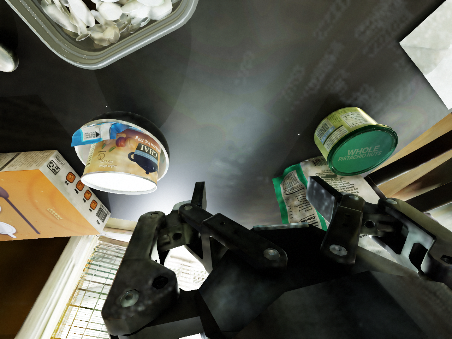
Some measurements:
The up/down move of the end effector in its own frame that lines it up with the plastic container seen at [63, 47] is 11.3 cm up.
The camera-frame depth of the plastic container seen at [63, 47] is 16.8 cm.
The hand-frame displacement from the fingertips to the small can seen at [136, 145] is 13.0 cm to the left, 1.9 cm up and 7.6 cm forward.
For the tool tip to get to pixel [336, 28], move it 10.7 cm to the right, 14.7 cm up and 9.9 cm forward.
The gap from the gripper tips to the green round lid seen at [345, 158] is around 18.1 cm.
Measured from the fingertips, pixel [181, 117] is 17.4 cm away.
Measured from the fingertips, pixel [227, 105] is 15.1 cm away.
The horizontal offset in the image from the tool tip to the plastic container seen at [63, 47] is 16.6 cm to the left.
